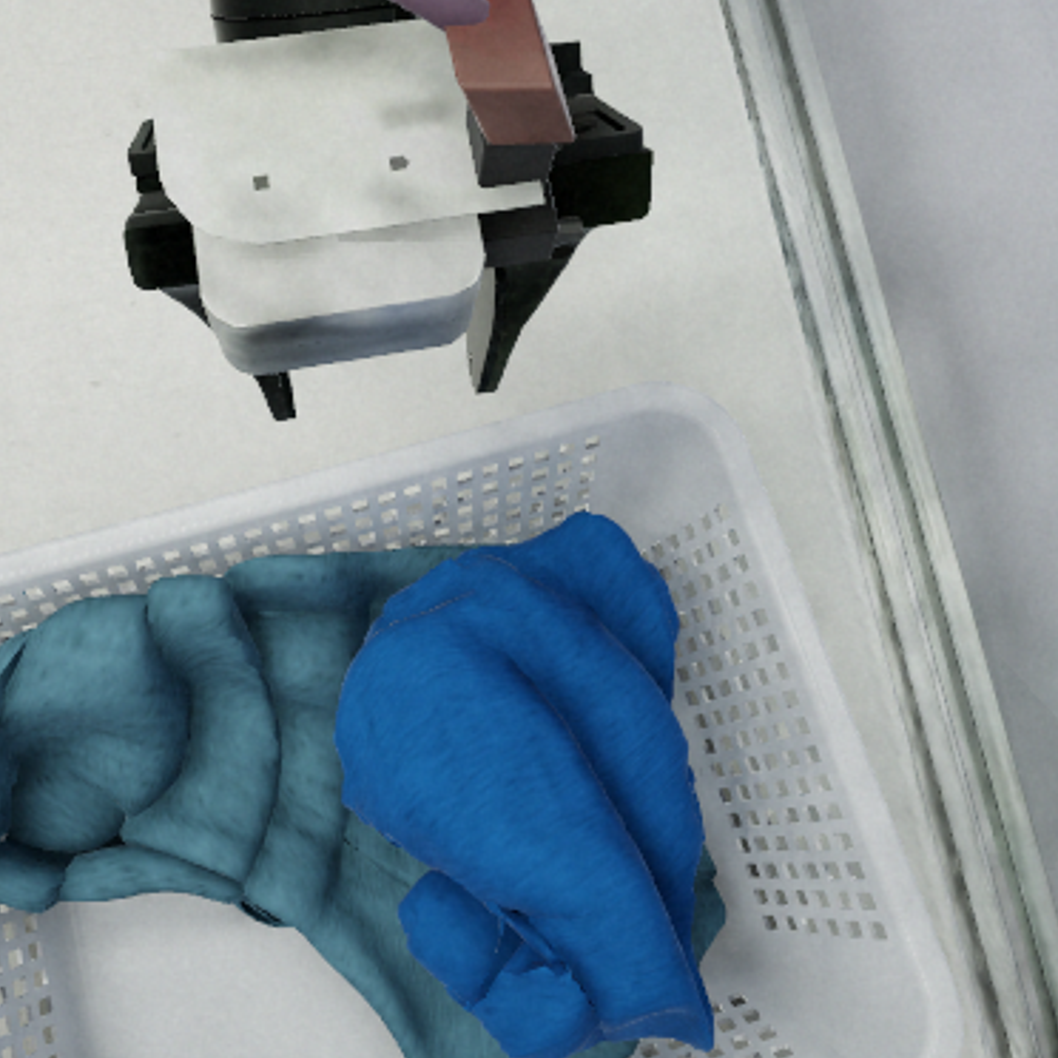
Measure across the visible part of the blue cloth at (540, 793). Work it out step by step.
Actual size ≈ 11.8 cm
Opposite edges: (355, 816), (693, 775)
Size in the image = √((693 - 355)² + (816 - 775)²) = 340 px
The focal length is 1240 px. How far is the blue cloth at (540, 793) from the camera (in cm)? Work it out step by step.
Depth = focal length · actual size / size in the image = 1240 · 11.8 / 340 = 43.0 cm
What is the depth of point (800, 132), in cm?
69.5
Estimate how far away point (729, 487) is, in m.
0.475
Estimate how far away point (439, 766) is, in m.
0.407
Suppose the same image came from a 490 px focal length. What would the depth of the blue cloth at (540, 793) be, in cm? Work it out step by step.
Depth = focal length · actual size / size in the image = 490 · 11.8 / 340 = 17.0 cm
